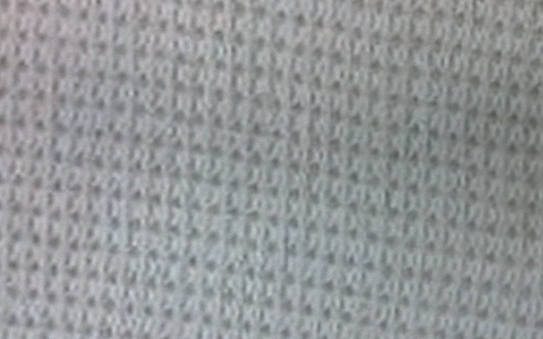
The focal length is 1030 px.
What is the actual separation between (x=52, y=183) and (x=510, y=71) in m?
0.18

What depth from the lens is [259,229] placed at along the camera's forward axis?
410 millimetres

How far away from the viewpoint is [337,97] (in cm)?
40.2

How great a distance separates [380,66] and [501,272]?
9.6cm

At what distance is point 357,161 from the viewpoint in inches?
15.99

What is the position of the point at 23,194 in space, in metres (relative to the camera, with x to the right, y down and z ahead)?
(-0.098, 0.010, 0.407)

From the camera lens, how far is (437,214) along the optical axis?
409 mm

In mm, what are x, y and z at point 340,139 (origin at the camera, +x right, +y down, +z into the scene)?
(27, -12, 405)

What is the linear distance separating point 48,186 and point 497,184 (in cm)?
17.7

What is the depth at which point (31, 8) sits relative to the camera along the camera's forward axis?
39.7 cm

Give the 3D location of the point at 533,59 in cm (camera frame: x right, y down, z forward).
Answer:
(10.3, -4.3, 40.1)

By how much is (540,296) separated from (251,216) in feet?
0.40

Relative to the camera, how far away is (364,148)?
405 millimetres

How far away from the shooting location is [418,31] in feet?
1.31

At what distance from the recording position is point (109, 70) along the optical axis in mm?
400

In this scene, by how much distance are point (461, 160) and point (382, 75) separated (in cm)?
4.6

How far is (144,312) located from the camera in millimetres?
414

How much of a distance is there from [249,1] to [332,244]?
102 mm
